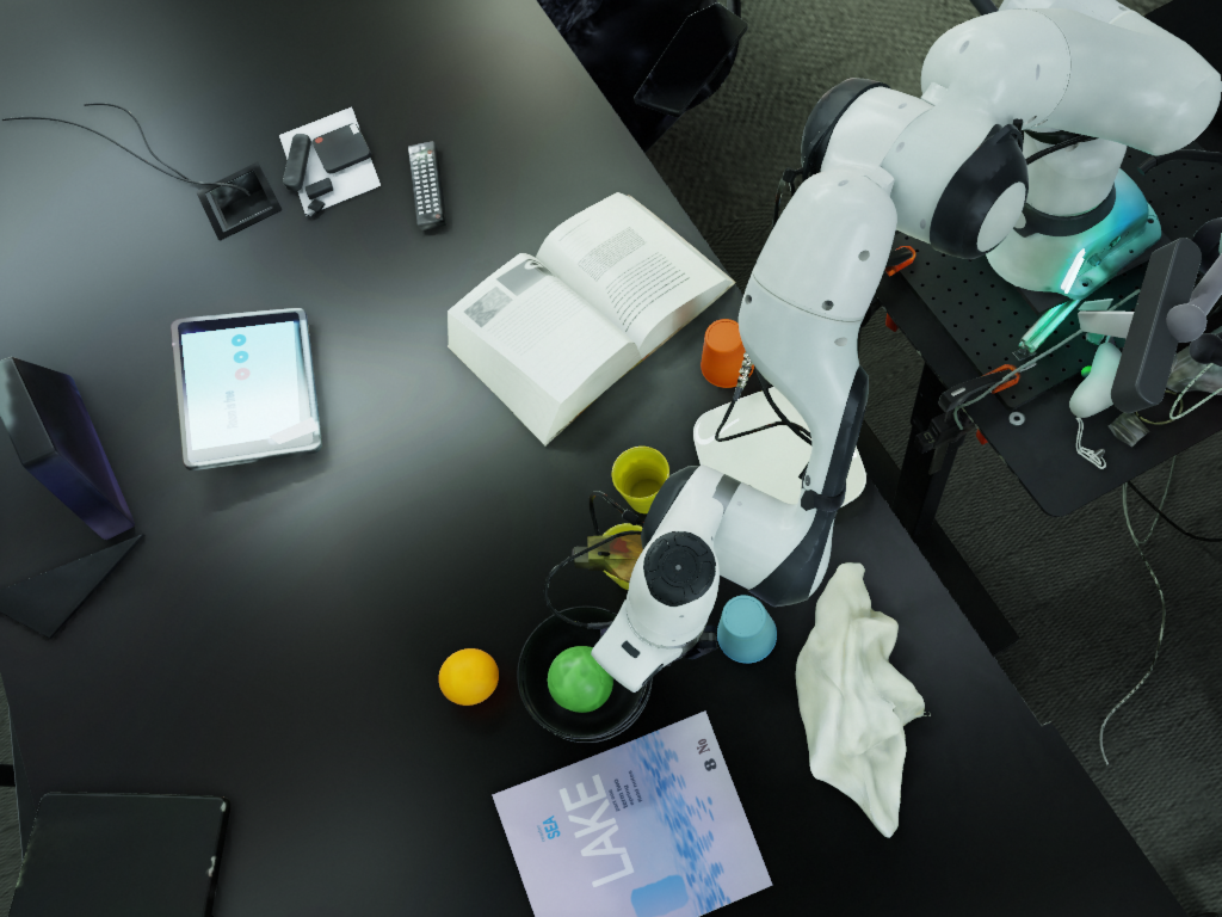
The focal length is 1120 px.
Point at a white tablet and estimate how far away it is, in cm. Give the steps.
Position in the image: (266, 388)
Opposite edges: (176, 395), (314, 382)
Size in the image = sqrt((314 - 176)^2 + (395 - 382)^2) = 139 px
Real size: about 20.5 cm
Distance = focal length * real size / size in the image = 1120 * 20.5 / 139 = 165.2 cm
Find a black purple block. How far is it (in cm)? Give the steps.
Position in the image: (67, 432)
Opposite edges: (20, 359), (93, 530)
Size in the image = sqrt((93 - 20)^2 + (530 - 359)^2) = 186 px
Real size: about 26.3 cm
Distance = focal length * real size / size in the image = 1120 * 26.3 / 186 = 158.4 cm
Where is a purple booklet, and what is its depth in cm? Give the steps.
Position in the image: (699, 855)
Opposite edges: (522, 882), (739, 799)
Size in the image = sqrt((739 - 522)^2 + (882 - 799)^2) = 232 px
Real size: about 28.6 cm
Distance = focal length * real size / size in the image = 1120 * 28.6 / 232 = 138.1 cm
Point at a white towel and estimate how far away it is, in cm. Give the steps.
Position in the image: (870, 711)
Opposite edges: (836, 569), (886, 837)
Size in the image = sqrt((886 - 836)^2 + (837 - 569)^2) = 273 px
Real size: about 32.9 cm
Distance = focal length * real size / size in the image = 1120 * 32.9 / 273 = 135.0 cm
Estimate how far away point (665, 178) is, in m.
2.711
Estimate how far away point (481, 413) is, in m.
1.671
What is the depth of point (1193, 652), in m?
2.078
